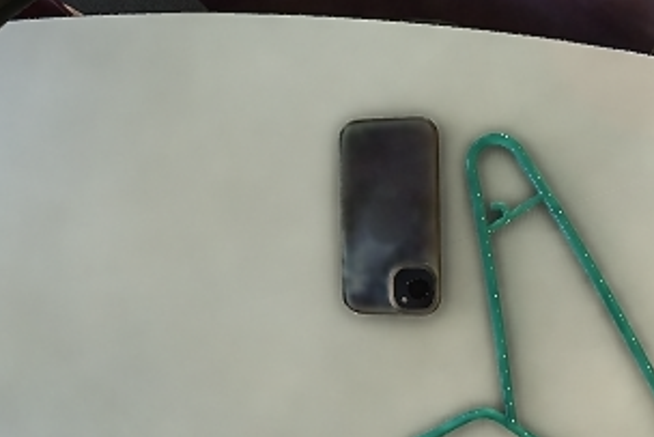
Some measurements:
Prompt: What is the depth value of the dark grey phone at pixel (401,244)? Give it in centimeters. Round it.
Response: Around 41 cm.

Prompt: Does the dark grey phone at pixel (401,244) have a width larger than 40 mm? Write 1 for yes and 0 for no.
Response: 1

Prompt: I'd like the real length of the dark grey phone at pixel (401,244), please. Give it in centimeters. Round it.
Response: Around 15 cm.

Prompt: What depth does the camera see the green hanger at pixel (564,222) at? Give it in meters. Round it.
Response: Around 0.38 m.

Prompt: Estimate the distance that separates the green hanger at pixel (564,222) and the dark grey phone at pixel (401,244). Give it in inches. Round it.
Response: Around 5 in.

